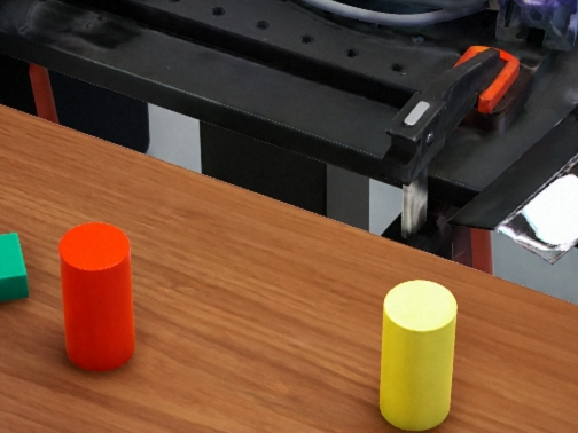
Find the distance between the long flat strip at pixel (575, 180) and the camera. The long flat strip at pixel (575, 180) appears at a camera distance of 131.3 cm.
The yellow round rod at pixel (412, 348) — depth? In this image, the depth of the yellow round rod at pixel (412, 348) is roughly 112.8 cm.
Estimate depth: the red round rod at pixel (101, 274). From the lens, the red round rod at pixel (101, 274) is about 114.7 cm away.
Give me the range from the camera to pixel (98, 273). The z-distance from the camera to pixel (98, 273) is 114.6 cm.
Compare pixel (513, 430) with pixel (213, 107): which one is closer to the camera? Of the two, pixel (513, 430) and pixel (213, 107), the one nearest the camera is pixel (513, 430).
